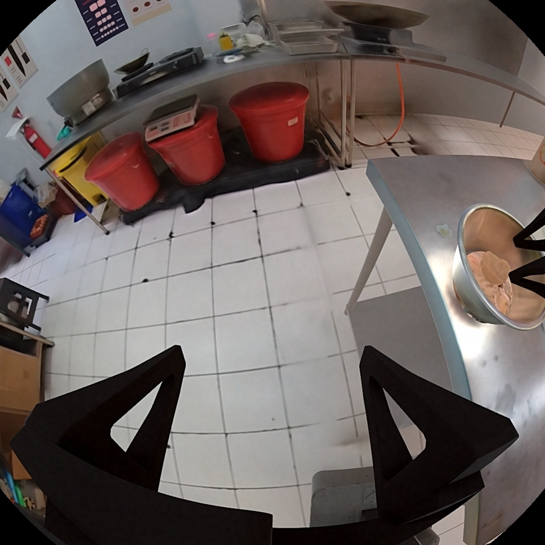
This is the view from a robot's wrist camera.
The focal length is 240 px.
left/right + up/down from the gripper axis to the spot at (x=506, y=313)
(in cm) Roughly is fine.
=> 32 cm to the right, then 6 cm down
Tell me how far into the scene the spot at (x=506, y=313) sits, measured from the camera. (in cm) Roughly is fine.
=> 21 cm
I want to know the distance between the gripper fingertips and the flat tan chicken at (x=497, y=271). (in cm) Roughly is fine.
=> 31 cm
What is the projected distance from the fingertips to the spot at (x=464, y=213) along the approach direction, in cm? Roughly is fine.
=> 16 cm
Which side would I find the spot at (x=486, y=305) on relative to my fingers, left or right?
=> right
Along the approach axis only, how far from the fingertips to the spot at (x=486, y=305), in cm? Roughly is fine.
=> 7 cm
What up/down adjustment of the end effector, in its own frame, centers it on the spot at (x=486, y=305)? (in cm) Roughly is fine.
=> 2 cm down
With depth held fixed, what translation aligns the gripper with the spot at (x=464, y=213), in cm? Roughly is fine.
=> 23 cm to the right, then 6 cm up
